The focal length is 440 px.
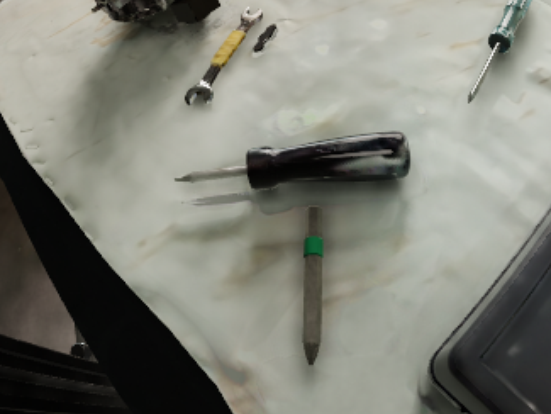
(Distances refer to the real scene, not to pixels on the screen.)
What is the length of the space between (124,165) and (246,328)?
0.453 feet

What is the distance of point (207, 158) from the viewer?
269 millimetres

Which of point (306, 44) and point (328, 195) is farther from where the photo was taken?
point (306, 44)

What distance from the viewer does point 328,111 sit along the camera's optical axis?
0.271m

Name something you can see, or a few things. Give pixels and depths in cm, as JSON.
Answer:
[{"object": "black screwdriver", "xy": [353, 153], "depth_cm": 22.7}, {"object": "spanner", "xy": [205, 85], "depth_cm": 29.1}]

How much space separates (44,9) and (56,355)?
16.97 inches

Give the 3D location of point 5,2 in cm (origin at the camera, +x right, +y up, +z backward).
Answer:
(-33.5, 26.4, -43.9)

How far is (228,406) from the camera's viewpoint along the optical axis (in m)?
0.202

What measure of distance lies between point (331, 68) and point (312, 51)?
2.2 centimetres

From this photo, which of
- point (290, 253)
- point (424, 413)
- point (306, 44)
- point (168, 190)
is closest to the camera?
point (424, 413)

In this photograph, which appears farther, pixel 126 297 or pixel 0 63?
pixel 0 63

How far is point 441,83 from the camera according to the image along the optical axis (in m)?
0.269

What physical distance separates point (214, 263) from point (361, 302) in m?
0.082

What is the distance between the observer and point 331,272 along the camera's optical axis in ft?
0.736

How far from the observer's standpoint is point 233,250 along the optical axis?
9.39 inches

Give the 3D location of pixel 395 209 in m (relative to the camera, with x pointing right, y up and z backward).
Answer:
(0.066, -0.001, -0.234)

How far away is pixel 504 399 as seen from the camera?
0.458 ft

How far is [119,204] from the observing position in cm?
26.5
